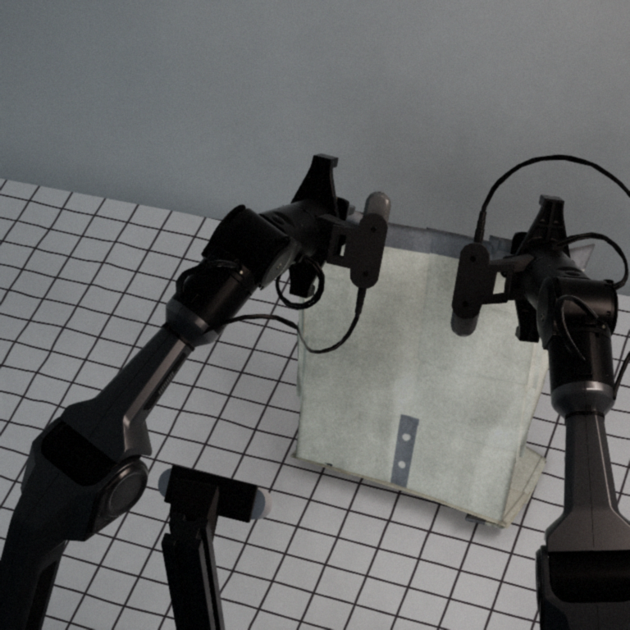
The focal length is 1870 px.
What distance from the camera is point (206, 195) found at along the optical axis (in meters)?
2.473

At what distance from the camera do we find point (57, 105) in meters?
2.434

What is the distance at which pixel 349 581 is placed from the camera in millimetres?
2095

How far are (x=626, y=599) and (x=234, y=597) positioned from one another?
622 millimetres

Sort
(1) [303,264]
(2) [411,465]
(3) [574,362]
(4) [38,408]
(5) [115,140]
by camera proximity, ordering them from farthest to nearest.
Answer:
(5) [115,140] → (4) [38,408] → (2) [411,465] → (1) [303,264] → (3) [574,362]

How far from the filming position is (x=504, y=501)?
208.4 cm

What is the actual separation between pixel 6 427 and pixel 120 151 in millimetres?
418

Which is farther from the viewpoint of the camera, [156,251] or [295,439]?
[156,251]

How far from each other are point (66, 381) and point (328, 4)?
1.858 ft

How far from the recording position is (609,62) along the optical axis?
6.933ft

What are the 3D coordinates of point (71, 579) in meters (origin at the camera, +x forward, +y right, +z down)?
(2.113, -0.274, 0.298)

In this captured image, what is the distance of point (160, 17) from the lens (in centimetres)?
226.9

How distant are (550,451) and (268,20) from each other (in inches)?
23.98

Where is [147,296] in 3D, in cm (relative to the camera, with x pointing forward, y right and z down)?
(240.8, -21.6, -2.4)

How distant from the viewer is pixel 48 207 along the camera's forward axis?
99.57 inches

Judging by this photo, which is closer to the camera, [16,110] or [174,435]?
[174,435]

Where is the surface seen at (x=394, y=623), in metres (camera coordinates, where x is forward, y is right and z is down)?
(2.055, 0.088, 0.338)

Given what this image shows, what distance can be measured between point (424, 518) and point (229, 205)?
552 millimetres

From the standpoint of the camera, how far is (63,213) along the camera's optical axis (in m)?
2.520

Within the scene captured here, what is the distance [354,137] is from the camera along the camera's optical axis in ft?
7.597

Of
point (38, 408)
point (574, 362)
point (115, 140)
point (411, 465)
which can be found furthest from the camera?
point (115, 140)

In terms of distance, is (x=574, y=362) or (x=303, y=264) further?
(x=303, y=264)

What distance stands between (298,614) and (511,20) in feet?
2.319
